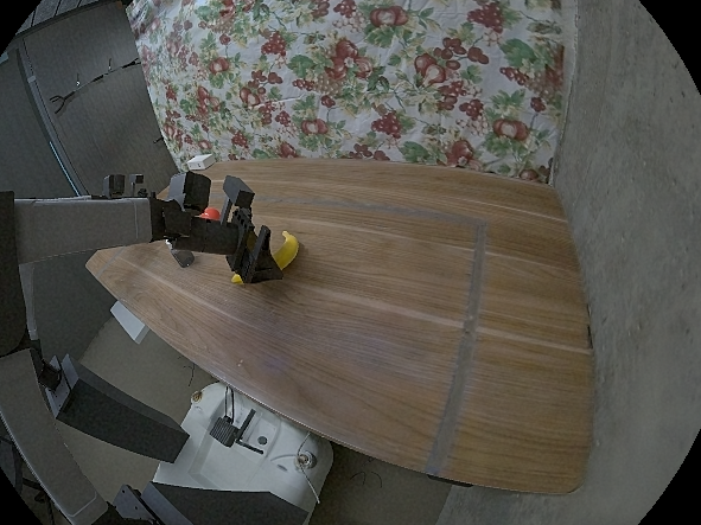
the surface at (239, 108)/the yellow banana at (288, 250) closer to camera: the yellow banana at (288, 250)
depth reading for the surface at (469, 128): 25.2 inches
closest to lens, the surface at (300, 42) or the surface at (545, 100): the surface at (545, 100)
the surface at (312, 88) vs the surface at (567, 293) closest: the surface at (567, 293)
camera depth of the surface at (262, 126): 34.2 inches
